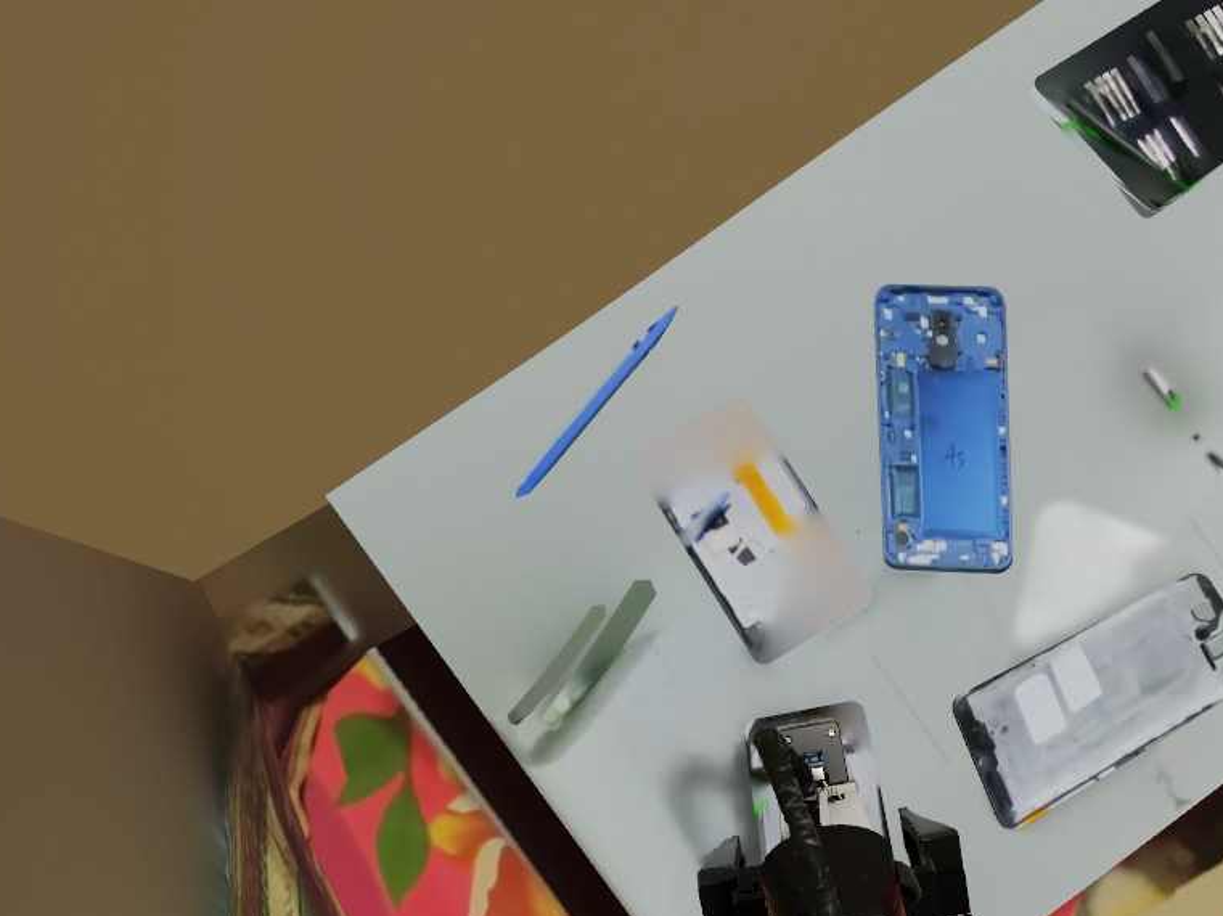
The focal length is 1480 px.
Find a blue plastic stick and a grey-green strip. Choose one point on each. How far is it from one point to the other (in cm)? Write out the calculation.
Blue plastic stick: at (542, 465), depth: about 89.5 cm
Grey-green strip: at (597, 659), depth: about 85.7 cm
Difference across the image: about 11.8 cm
Depth difference = 89.5 - 85.7 = 3.8 cm
Distance = sqrt(difference across the image^2 + depth difference^2) = sqrt(11.8^2 + 3.8^2) = 12.4 cm
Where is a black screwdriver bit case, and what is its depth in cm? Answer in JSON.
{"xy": [1149, 97], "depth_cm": 90.5}
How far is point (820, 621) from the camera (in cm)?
86.2
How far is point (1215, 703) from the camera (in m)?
0.83
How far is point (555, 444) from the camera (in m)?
0.90
